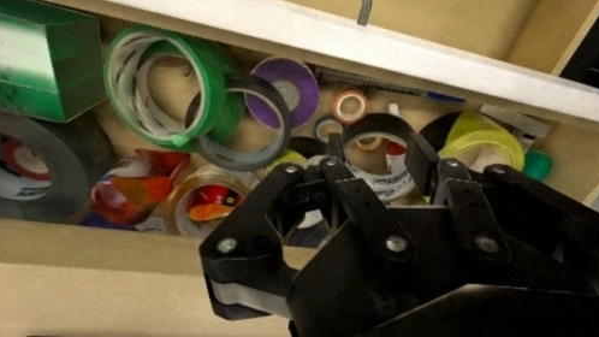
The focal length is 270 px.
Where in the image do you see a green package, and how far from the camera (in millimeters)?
(7, 68), 219 millimeters

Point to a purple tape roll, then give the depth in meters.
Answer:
[300,82], 0.260 meters

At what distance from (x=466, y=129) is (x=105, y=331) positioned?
1.215 ft

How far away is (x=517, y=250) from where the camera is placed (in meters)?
0.077

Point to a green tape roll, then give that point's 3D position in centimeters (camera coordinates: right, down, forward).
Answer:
[129,104], at (-14.2, -5.6, 24.5)

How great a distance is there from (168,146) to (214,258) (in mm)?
246

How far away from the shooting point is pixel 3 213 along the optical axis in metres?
0.312

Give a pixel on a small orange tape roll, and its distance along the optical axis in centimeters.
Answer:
[353,93], 27.3 centimeters

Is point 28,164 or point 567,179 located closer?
point 567,179

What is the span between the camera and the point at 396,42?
165mm

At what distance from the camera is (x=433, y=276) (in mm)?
71

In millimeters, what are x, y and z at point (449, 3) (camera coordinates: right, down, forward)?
(216, -238, 362)

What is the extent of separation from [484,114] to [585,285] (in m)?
0.291

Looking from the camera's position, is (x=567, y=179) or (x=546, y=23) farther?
(x=546, y=23)

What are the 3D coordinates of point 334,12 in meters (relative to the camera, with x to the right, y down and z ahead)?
(0.052, -0.221, 0.373)

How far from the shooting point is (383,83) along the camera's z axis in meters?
0.265

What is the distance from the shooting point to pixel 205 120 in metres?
0.222

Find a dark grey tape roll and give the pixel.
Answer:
[247, 82]

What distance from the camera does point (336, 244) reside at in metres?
0.084

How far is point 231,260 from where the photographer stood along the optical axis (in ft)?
0.256

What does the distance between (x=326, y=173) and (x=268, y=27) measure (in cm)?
10.2

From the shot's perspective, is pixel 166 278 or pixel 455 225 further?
pixel 166 278
